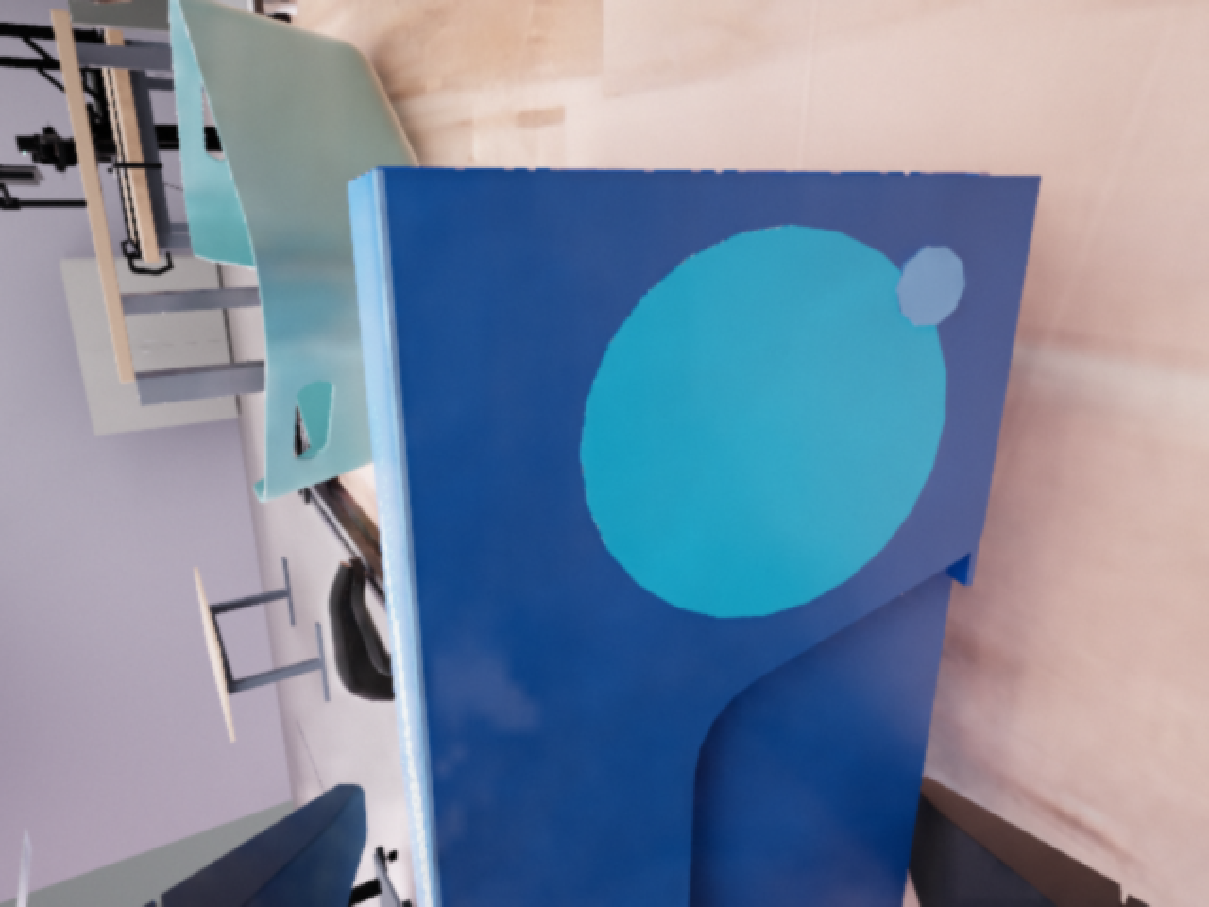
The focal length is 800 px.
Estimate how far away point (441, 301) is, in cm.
6.6
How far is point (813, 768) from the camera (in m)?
0.100
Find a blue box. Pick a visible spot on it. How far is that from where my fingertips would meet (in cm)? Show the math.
Where the fingertips would meet: at (628, 796), depth ≈ 12.4 cm
Blue box: at (679, 588), depth ≈ 8.1 cm
Ahead = object depth - fingertip depth = 8.1 - 12.4 = -4.3 cm
Right of the fingertips ≈ 0.4 cm
Down from the fingertips ≈ -3.9 cm
Straight-line distance = √(ahead² + right² + down²) = √((-4.3)² + 0.4² + (-3.9)²) = 5.8 cm
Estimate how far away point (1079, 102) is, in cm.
11.5
